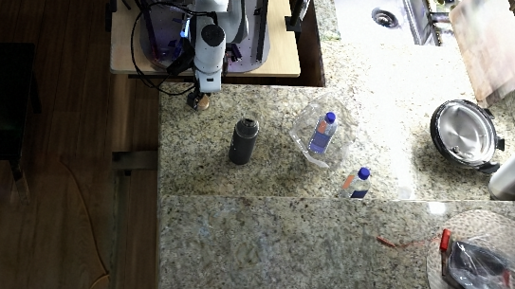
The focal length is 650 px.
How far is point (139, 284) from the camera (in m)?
2.683
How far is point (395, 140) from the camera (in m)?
2.146
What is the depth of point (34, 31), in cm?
344.1
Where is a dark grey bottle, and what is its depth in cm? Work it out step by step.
Pixel: (242, 136)
Edge pixels: (233, 134), (255, 141)
Size in the image = √((255 - 233)² + (141 - 134)²) = 23 px
Real size ≈ 6.9 cm
Distance = focal length · real size / size in the image = 650 · 6.9 / 23 = 195.0 cm
